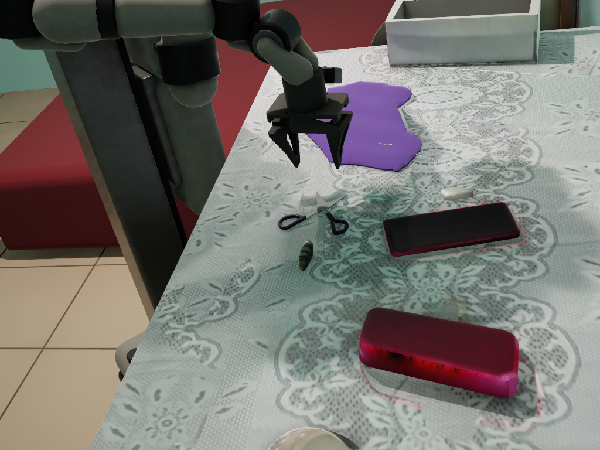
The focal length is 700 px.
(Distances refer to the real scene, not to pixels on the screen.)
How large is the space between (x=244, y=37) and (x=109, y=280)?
60.59 inches

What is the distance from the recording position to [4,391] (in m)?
1.944

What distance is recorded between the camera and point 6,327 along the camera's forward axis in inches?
85.57

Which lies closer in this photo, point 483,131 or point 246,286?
point 246,286

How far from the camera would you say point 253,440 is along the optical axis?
72.5 centimetres

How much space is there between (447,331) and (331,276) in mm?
205

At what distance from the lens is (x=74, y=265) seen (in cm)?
238.8

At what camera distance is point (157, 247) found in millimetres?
1370

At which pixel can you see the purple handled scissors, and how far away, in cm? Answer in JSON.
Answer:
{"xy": [323, 207], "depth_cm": 104.5}

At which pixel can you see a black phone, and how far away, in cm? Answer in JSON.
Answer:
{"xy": [426, 233], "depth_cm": 94.1}

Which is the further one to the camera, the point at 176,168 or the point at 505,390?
the point at 176,168

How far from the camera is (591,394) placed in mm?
702

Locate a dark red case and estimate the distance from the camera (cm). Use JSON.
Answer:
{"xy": [425, 343], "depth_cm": 74.5}

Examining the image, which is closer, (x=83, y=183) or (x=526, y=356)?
(x=526, y=356)

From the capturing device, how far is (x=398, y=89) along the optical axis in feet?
4.318

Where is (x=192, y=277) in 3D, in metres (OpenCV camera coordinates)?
(-0.148, 0.072, 0.966)

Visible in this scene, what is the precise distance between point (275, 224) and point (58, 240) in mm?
1551

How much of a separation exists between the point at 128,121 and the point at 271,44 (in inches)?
17.11

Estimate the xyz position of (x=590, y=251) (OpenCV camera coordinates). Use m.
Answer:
(0.361, 0.033, 0.875)

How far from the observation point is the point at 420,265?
90.7 cm
